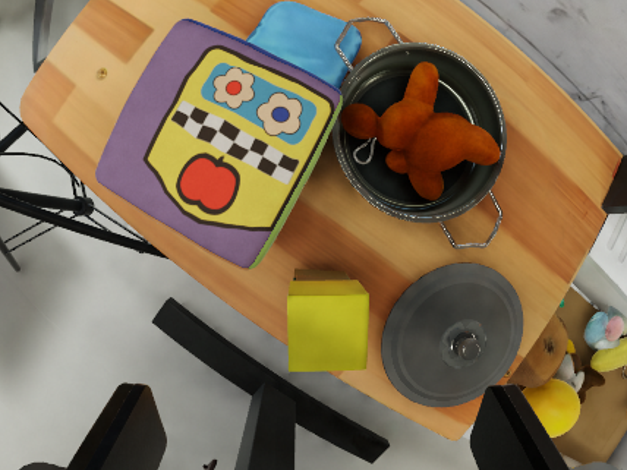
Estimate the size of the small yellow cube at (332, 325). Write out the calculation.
True size ~ 2.8 cm
Edges: (287, 325), (367, 325)
Size in pixels = 367 - 287 = 80 px
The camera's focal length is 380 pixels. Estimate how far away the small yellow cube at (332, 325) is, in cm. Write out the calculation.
Distance from the camera = focal length * true size / size in pixels = 380 * 2.8 / 80 = 13.3 cm
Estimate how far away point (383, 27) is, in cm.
22.6
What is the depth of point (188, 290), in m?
0.77
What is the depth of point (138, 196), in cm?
13.6
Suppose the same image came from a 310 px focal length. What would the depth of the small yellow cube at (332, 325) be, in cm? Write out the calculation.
Distance from the camera = focal length * true size / size in pixels = 310 * 2.8 / 80 = 10.8 cm
